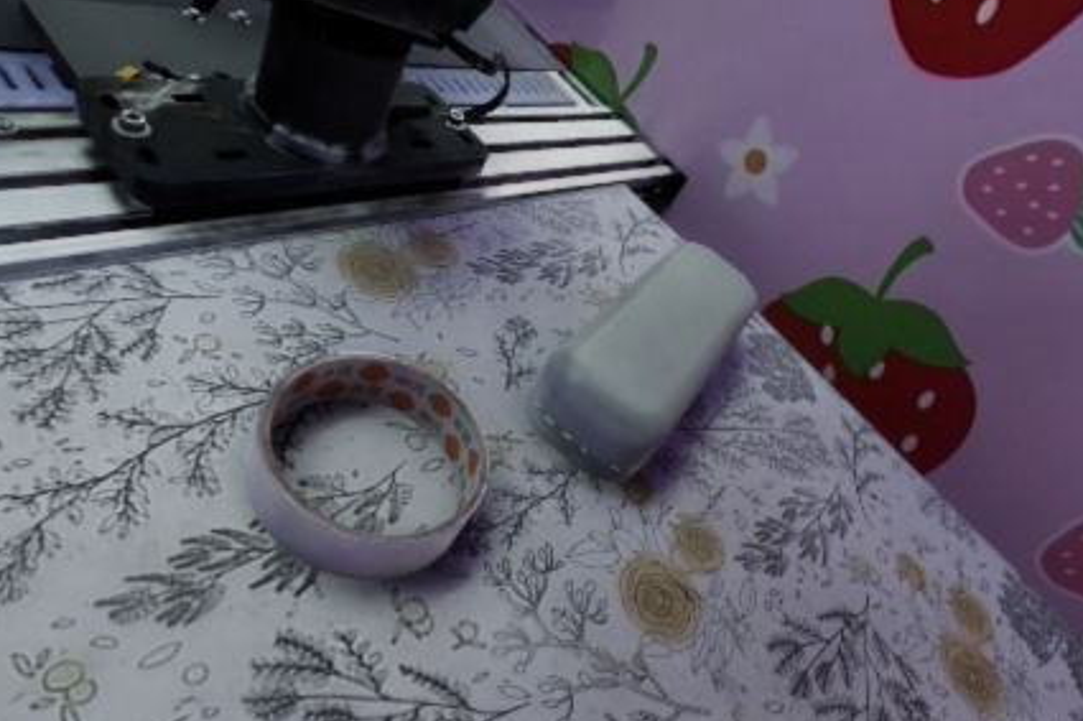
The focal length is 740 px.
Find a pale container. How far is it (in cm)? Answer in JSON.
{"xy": [684, 309], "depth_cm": 39.4}
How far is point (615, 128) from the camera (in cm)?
61.0
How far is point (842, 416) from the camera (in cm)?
47.4
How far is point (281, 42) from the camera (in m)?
0.327
